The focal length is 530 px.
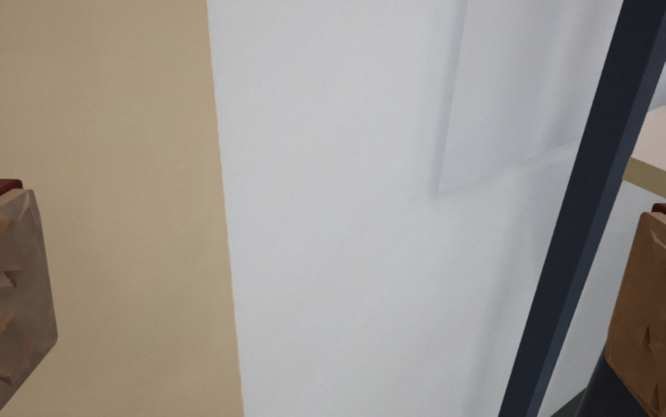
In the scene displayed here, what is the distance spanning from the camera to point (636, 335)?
0.066 metres

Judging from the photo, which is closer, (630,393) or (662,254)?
(662,254)

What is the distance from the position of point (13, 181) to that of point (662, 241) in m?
0.078

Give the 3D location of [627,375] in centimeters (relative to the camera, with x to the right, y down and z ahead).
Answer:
(3.7, 2.1, 6.7)

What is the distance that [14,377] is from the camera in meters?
0.062

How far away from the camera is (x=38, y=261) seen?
6.6 cm

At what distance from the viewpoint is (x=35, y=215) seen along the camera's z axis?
6.6 cm

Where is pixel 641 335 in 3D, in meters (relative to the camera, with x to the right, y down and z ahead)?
(0.038, 0.016, 0.065)

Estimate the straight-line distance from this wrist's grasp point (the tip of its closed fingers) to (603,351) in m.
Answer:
0.860

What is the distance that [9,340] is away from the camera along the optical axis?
0.061 m

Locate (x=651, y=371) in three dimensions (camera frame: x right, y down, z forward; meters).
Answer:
(0.038, 0.019, 0.064)

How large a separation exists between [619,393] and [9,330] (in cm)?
89.4

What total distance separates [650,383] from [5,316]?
0.248 feet

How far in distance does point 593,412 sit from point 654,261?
910 millimetres

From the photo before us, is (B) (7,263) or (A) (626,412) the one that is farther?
(A) (626,412)

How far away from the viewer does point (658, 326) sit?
0.062 m

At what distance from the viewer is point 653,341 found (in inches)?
2.50

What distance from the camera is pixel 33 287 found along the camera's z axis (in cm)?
6.6

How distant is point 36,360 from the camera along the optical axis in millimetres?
67

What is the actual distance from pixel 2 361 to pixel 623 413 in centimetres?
91.1

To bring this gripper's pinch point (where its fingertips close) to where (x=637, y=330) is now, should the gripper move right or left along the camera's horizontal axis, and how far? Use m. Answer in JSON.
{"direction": "right", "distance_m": 0.037}

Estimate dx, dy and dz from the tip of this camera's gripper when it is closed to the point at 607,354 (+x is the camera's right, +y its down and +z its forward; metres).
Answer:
(0.038, 0.011, 0.003)
